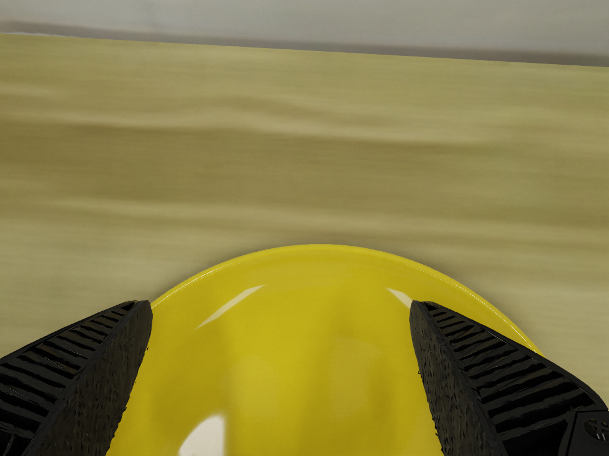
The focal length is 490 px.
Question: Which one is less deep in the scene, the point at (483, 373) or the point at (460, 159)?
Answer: the point at (483, 373)

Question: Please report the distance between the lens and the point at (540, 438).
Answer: 0.094 m

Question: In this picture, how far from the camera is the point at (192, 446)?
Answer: 0.185 m

